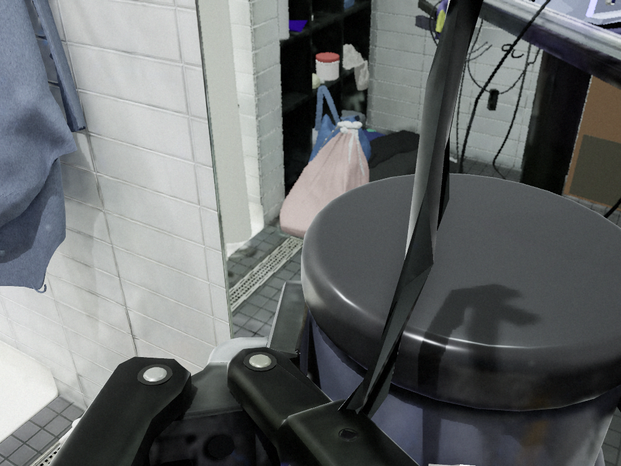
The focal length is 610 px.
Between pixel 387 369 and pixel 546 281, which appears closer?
pixel 387 369

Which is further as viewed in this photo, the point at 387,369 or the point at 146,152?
the point at 146,152

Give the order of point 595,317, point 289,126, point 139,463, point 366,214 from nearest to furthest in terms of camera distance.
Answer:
point 139,463 → point 595,317 → point 366,214 → point 289,126

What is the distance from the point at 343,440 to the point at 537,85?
57.6 cm

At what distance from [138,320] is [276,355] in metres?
1.147

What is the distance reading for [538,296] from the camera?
11.9 cm

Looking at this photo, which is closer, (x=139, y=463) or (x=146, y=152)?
(x=139, y=463)

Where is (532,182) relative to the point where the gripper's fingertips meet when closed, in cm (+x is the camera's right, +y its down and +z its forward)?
(19.6, -7.3, 47.5)

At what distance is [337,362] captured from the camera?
0.127 metres

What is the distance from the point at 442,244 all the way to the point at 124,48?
833mm

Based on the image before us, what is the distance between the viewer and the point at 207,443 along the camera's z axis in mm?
110

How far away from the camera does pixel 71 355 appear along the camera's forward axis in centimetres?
144.0

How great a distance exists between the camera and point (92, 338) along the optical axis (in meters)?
1.340

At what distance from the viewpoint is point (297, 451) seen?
0.090 metres

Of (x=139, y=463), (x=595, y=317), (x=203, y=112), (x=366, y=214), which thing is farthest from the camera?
(x=203, y=112)

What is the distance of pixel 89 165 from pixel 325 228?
0.988 m

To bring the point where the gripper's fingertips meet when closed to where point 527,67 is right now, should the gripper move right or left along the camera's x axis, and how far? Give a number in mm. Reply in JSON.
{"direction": "right", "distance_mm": 172}

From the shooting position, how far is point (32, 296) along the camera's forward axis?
139.7cm

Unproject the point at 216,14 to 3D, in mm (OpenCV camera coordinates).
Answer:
(-116, -268, 750)

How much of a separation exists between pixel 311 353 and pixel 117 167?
92.9 centimetres

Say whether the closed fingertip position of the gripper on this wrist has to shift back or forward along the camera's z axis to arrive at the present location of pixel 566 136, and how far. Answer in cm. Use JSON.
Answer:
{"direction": "forward", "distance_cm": 43.4}

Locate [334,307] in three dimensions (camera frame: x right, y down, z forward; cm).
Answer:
(0.5, 1.4, 11.9)

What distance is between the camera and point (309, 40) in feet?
2.295

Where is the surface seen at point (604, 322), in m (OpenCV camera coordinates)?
(0.054, 0.017, 0.112)

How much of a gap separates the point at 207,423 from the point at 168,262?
38.52 inches

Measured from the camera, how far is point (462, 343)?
10.6cm

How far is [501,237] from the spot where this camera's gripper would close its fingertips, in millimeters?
35
